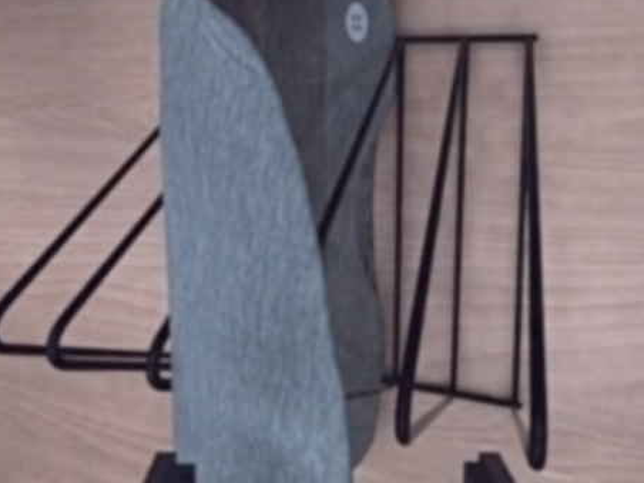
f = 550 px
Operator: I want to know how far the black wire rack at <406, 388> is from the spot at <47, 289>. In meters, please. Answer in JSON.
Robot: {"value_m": 0.339}
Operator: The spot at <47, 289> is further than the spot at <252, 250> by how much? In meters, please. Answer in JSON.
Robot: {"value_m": 0.281}
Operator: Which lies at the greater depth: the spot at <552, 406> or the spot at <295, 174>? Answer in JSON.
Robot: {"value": "spot at <552, 406>"}
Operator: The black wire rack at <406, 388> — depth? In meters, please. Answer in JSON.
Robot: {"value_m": 0.131}
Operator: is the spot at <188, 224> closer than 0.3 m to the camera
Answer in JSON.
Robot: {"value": true}
